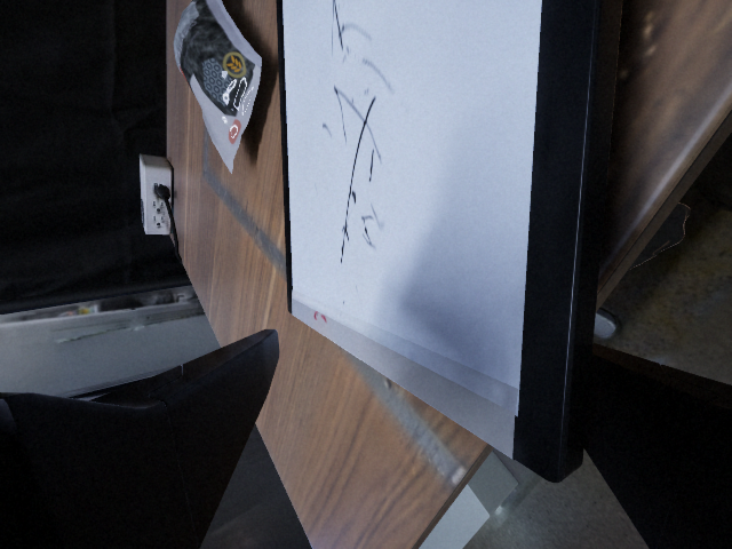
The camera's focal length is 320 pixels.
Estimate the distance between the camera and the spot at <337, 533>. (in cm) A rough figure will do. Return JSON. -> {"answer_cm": 25}
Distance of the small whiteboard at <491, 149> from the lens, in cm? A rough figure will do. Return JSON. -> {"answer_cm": 9}
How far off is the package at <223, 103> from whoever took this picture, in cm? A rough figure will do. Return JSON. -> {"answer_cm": 27}
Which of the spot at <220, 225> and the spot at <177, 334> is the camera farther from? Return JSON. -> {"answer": "spot at <177, 334>"}
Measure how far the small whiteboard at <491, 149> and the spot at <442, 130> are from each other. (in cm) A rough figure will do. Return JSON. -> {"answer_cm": 2}
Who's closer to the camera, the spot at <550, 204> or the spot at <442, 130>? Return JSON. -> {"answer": "spot at <550, 204>"}
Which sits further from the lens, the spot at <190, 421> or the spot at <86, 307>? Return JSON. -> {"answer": "spot at <86, 307>"}
